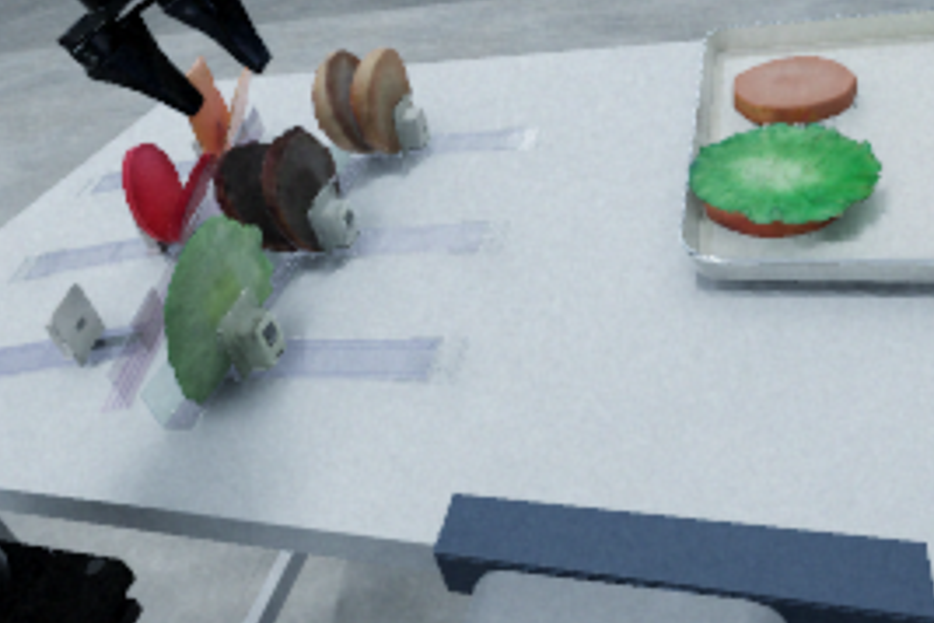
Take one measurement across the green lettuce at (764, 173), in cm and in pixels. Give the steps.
Real size ≈ 11.8 cm
Edges: (689, 173), (877, 173)
Size in pixels = 877 - 689 = 188 px
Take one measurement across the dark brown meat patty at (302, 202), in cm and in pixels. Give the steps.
Real size ≈ 9.1 cm
Edges: (302, 126), (302, 252)
Size in pixels = 252 - 126 = 126 px
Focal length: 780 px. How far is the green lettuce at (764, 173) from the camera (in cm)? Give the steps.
Distance = focal length × real size / size in pixels = 780 × 11.8 / 188 = 49.0 cm
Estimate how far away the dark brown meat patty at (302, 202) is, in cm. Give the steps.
Distance = focal length × real size / size in pixels = 780 × 9.1 / 126 = 56.3 cm
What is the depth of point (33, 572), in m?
0.36
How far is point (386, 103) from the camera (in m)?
0.68
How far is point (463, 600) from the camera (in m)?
1.16
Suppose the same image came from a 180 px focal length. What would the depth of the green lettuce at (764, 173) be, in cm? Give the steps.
Distance = focal length × real size / size in pixels = 180 × 11.8 / 188 = 11.3 cm
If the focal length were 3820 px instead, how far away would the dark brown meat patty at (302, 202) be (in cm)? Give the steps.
Distance = focal length × real size / size in pixels = 3820 × 9.1 / 126 = 275.9 cm
